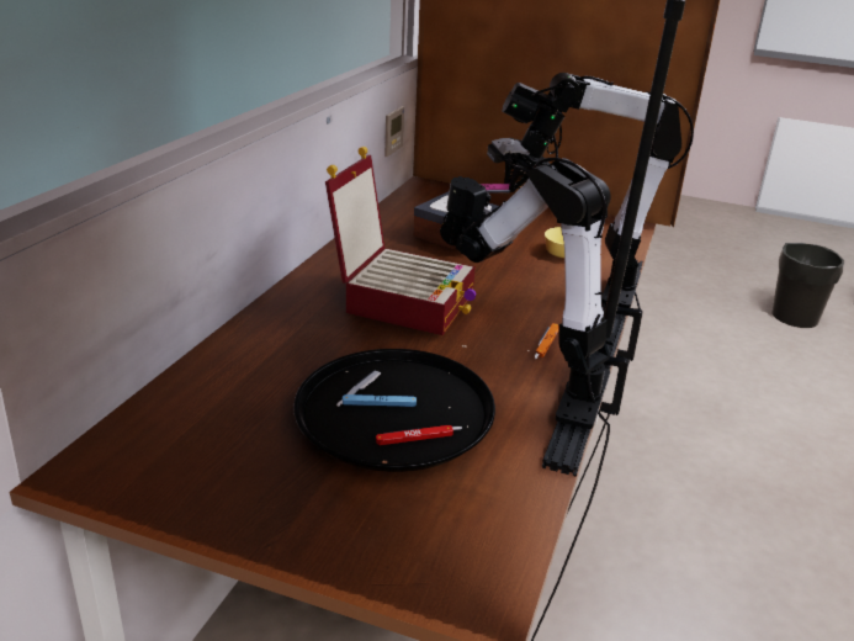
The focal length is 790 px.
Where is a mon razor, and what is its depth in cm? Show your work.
Location: (410, 435)
Opposite edges: (375, 440), (462, 428)
Apparent size = sqrt((462 - 375)^2 + (440 - 428)^2) = 88 px
Real size: about 15.5 cm
Depth = focal length * real size / apparent size = 790 * 15.5 / 88 = 139.1 cm
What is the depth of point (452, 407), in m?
1.468
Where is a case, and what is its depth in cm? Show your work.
Location: (438, 284)
Opposite edges: (327, 199), (447, 329)
Apparent size = sqrt((447 - 327)^2 + (329 - 199)^2) = 177 px
Real size: about 37.3 cm
Depth = focal length * real size / apparent size = 790 * 37.3 / 177 = 166.5 cm
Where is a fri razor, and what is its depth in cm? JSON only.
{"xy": [364, 400], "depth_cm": 144.8}
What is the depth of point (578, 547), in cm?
218.8
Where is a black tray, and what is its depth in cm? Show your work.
Location: (471, 396)
Opposite edges: (293, 410), (495, 410)
Apparent size = 495 - 293 = 202 px
Real size: about 36.3 cm
Depth = focal length * real size / apparent size = 790 * 36.3 / 202 = 142.0 cm
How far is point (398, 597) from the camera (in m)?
1.076
